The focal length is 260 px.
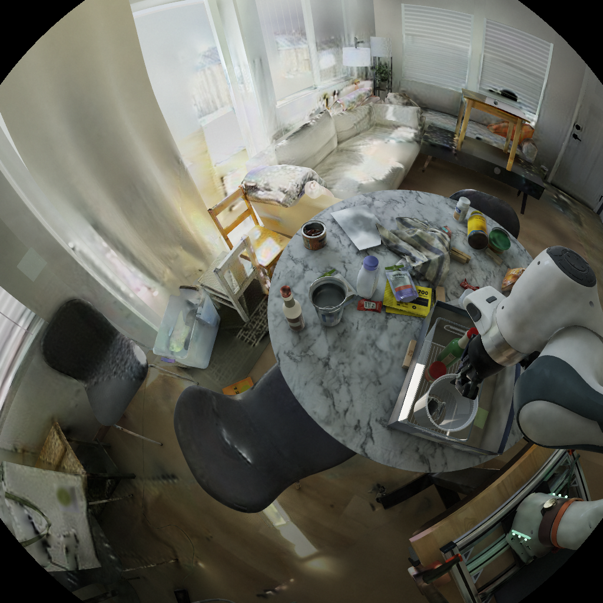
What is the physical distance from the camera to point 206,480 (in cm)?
47.3

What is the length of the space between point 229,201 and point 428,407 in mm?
1407

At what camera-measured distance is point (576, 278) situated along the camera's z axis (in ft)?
0.472

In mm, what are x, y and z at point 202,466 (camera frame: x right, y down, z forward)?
(-240, 402, 501)

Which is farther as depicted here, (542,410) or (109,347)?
(109,347)

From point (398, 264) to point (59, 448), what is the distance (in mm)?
1866

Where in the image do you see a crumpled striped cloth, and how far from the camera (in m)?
(429, 260), 0.680 m

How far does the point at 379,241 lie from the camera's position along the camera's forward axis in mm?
824

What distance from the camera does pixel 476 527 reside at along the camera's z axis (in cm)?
35.4

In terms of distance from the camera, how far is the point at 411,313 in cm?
68.3

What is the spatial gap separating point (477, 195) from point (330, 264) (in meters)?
0.749

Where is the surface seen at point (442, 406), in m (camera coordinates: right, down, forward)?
(0.319, 0.236, 0.484)

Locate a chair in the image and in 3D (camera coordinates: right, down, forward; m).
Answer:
(83,340), at (-1.133, 0.200, 0.979)

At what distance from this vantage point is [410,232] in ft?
2.559

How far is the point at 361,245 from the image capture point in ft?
2.692

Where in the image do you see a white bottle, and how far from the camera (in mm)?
(365, 288), 669 mm

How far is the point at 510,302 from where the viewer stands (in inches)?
9.42

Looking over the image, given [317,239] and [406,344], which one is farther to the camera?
[317,239]

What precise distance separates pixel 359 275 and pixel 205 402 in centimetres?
58.8
